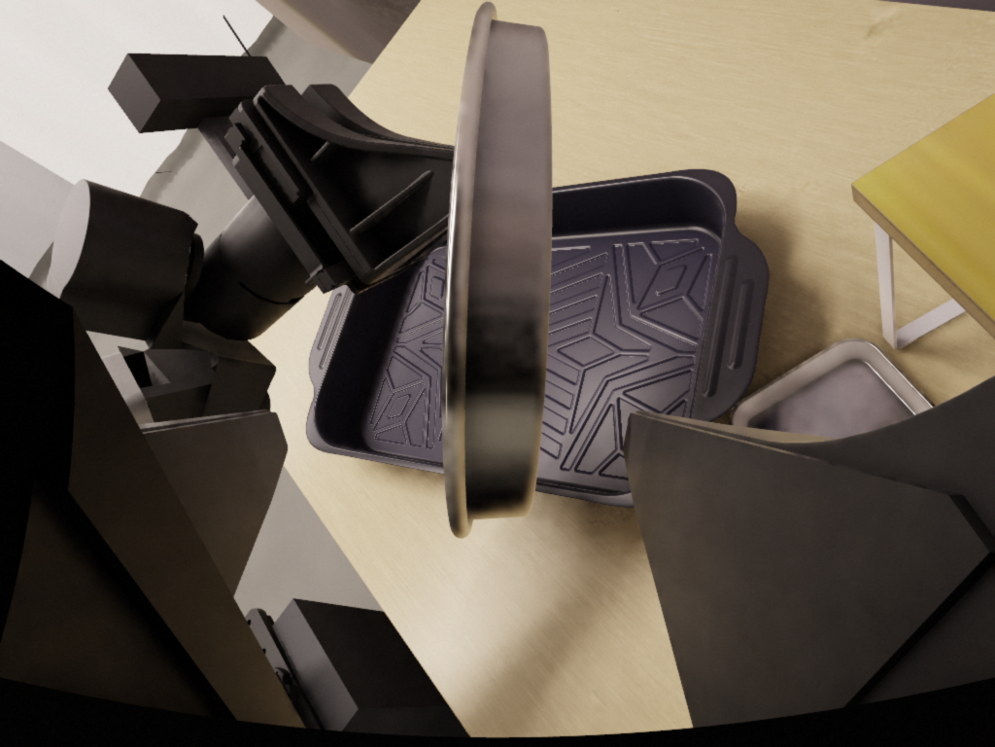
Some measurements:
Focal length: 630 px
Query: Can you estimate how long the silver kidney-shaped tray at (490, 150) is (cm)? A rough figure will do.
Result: 13cm
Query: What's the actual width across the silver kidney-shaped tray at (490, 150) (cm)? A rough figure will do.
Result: 2cm
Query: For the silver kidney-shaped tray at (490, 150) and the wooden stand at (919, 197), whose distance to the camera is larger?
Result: the wooden stand
